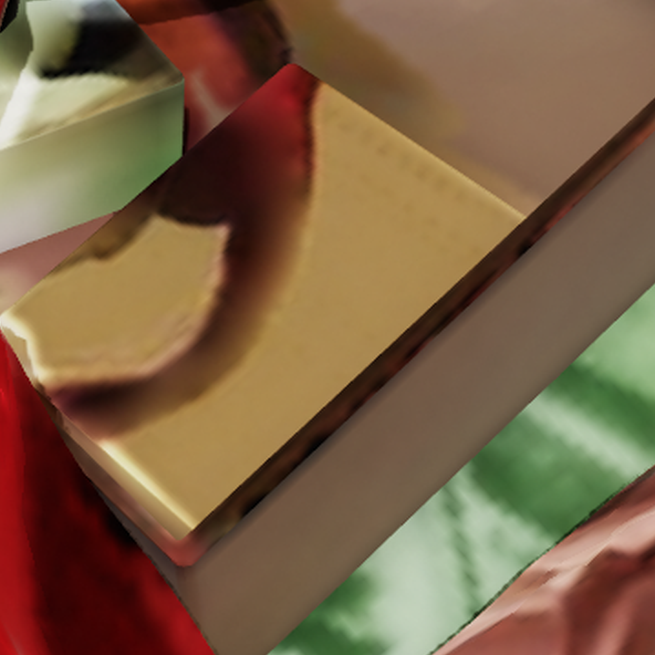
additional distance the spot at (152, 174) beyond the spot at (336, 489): 3.0 inches.
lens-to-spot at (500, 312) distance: 20.2 inches.
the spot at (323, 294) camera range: 22.4 inches.
